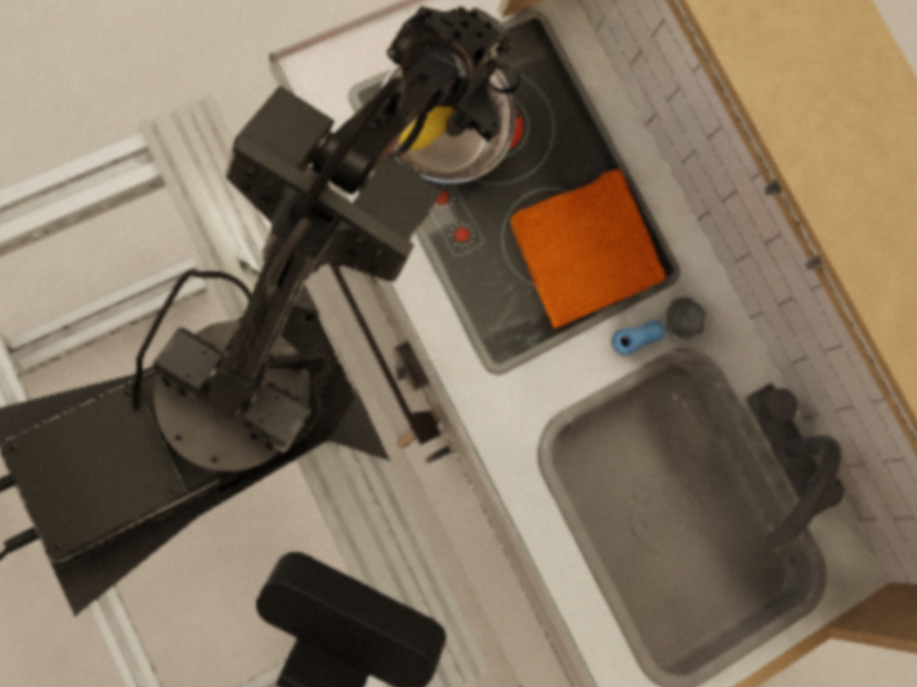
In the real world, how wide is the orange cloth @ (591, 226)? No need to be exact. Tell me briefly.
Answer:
About 4 inches across.
